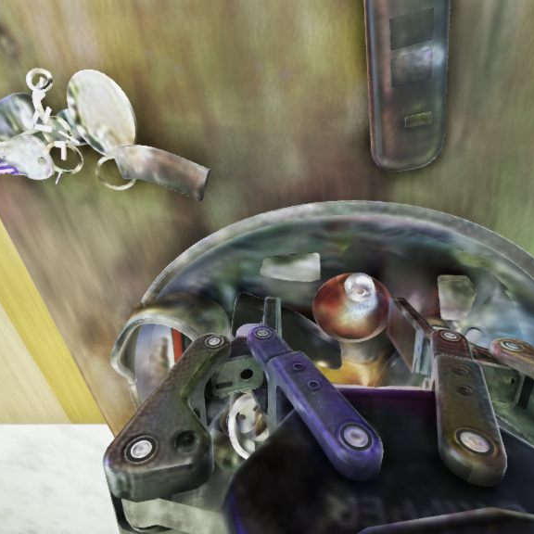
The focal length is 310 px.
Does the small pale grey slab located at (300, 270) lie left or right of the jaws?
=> left
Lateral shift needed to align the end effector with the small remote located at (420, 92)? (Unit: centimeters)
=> 3.7 centimeters right
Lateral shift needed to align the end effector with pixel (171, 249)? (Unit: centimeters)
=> 10.2 centimeters left
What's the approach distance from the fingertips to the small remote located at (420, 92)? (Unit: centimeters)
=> 1.2 centimeters
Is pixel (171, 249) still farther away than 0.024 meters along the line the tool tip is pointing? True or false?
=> true
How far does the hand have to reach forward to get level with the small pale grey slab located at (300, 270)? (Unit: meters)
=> 0.024 meters
